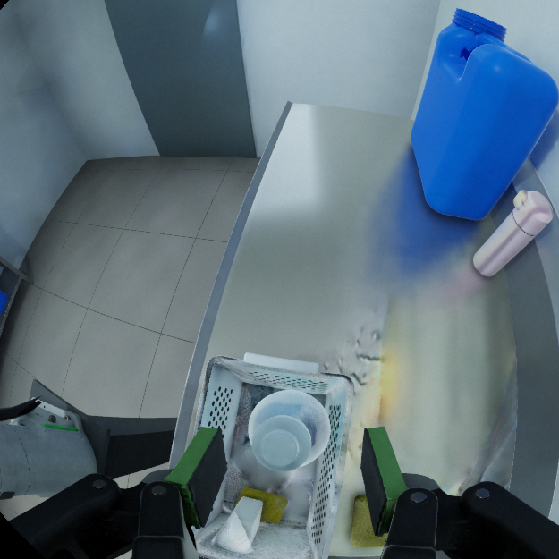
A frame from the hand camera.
How far is the white pointed block @ x=249, y=516 from where the picture was taken?
Options: 239mm | 142mm
239mm
In this image, which is closer: the blue container @ x=480, y=95 or the pink thermos @ x=507, y=234?
Options: the blue container | the pink thermos
the blue container
What is the direct line distance between the blue container @ x=480, y=95 and the surface at x=320, y=482?
Options: 1265mm | 593mm
593mm
Looking at this photo, what's the depth of the yellow sponge @ x=275, y=502?
Options: 527mm | 153mm | 284mm
284mm
Less than 690mm between the lens and the surface at x=123, y=258?
Options: Yes | No
No
What's the depth of the surface at x=419, y=14 in this frame?
Options: 741mm | 474mm
741mm
how far is it the yellow sponge @ x=275, y=502 to the surface at x=123, y=258
Options: 2482mm | 1735mm
1735mm
